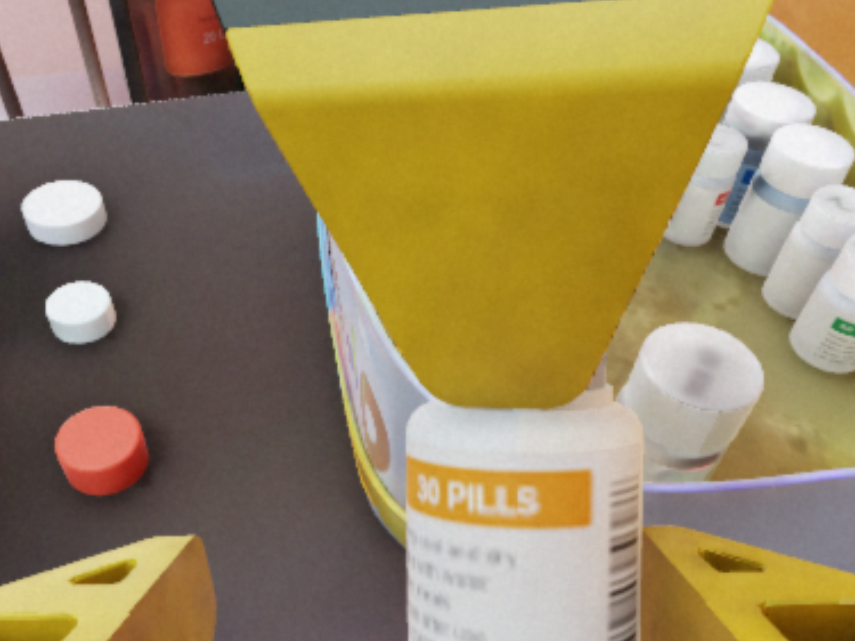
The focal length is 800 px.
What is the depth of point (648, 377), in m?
0.224
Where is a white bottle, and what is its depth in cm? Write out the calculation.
Position in the image: (548, 512)
Opposite edges: (408, 547), (640, 547)
Size in the image = 640 - 408 = 232 px
Physical size ≈ 2.4 cm
Depth = focal length × physical size / size in the image = 800 × 2.4 / 232 = 8.3 cm
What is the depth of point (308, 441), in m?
0.285
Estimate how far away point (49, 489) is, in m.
0.267
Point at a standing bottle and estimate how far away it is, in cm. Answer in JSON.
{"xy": [849, 322], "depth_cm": 29.5}
